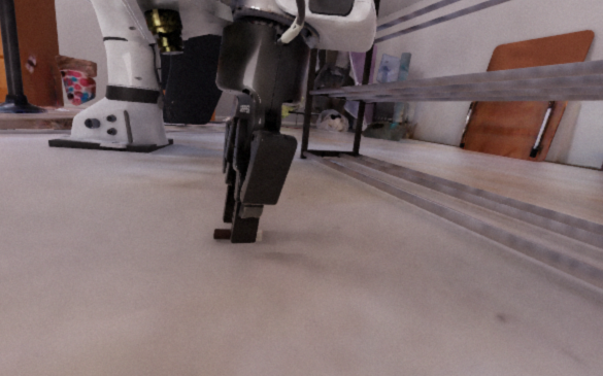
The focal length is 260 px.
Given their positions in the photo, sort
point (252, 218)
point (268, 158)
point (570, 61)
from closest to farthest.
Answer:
point (268, 158), point (252, 218), point (570, 61)

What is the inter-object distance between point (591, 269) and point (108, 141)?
2.626 feet

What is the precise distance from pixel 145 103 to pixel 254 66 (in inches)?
22.08

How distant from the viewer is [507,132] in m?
1.353

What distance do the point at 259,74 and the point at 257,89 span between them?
1.0 cm

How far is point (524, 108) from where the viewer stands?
4.252ft

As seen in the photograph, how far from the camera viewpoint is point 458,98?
18.57 inches

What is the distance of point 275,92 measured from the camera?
0.190m

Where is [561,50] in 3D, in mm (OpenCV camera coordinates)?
(1268, -673, 1182)

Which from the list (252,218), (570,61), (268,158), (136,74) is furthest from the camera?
(570,61)

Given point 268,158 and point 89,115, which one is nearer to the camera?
point 268,158

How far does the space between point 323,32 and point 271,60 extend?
0.160 feet

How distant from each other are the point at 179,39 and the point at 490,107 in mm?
1759

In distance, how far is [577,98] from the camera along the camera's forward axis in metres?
0.325

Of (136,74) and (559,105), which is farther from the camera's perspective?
(559,105)

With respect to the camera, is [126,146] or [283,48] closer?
[283,48]

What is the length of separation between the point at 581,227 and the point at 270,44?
44.5 centimetres

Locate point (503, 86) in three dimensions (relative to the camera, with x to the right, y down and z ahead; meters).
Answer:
(0.247, -0.126, 0.301)

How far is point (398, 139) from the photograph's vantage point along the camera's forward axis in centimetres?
172.5

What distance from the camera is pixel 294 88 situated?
20.0 cm

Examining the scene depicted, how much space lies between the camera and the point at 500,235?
267 millimetres

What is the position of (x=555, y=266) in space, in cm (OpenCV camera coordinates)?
(22.2, 6.7, 23.0)

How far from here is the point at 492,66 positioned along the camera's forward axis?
145.7 centimetres
